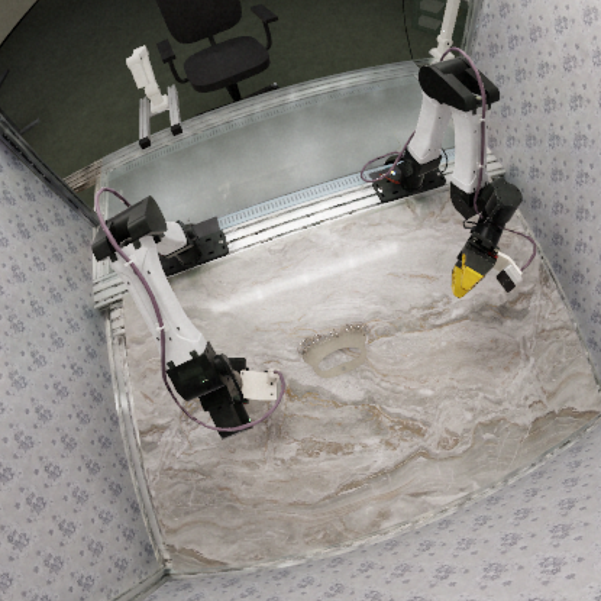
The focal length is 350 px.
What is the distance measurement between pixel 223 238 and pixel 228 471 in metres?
0.557

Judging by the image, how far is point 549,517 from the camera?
38.5 centimetres

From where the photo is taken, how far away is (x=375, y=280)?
0.794 meters

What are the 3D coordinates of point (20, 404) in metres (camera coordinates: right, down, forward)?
(-0.513, 0.200, 0.486)

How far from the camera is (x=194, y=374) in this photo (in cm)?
46.8

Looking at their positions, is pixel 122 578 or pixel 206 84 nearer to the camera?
pixel 122 578

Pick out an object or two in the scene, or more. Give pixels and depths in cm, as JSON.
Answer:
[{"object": "grey key holder", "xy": [348, 341], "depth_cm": 75.1}]

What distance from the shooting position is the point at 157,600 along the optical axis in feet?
1.646

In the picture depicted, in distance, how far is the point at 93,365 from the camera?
77.3 centimetres

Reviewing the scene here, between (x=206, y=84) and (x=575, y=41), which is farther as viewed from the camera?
(x=206, y=84)

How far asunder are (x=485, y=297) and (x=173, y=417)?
0.775 m

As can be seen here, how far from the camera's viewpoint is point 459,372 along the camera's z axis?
703mm

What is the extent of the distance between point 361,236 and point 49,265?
0.772 meters

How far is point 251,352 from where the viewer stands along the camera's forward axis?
2.530 feet

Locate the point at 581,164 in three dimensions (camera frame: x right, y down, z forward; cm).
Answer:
(63.0, -29.3, 56.6)

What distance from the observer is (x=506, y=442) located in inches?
25.08

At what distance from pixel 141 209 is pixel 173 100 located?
91.8cm

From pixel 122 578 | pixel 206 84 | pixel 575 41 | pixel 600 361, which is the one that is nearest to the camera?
pixel 575 41
